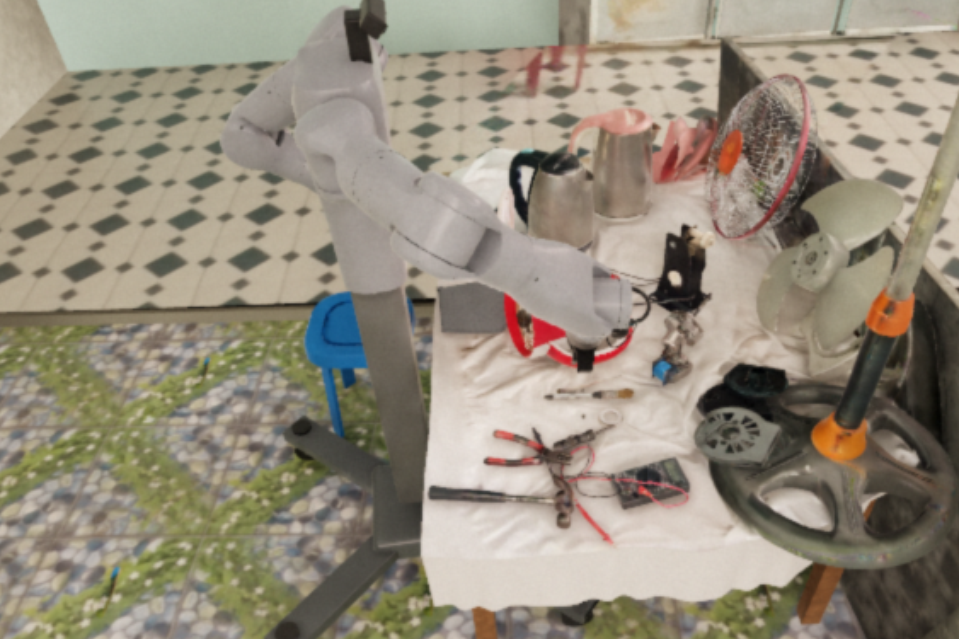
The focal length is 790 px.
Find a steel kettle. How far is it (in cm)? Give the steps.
Position in the image: (629, 155)
Endpoints: (605, 219), (617, 109)
Size in pixels = √((617 − 605)² + (219 − 109)²) = 111 px
Actual size ≈ 27.1 cm
Distance = focal length × actual size / size in pixels = 790 × 27.1 / 111 = 192.9 cm
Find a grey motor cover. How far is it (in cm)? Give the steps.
Position in the image: (714, 431)
Endpoints: (702, 420), (769, 454)
Size in pixels = √((769 − 702)² + (454 − 420)²) = 75 px
Actual size ≈ 14.6 cm
Distance = focal length × actual size / size in pixels = 790 × 14.6 / 75 = 153.8 cm
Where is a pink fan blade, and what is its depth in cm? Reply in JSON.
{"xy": [689, 154], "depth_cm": 218.6}
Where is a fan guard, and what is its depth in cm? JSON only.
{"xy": [728, 162], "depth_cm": 186.9}
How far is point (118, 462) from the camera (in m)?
2.431
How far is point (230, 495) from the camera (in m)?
2.318
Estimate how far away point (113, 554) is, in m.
2.187
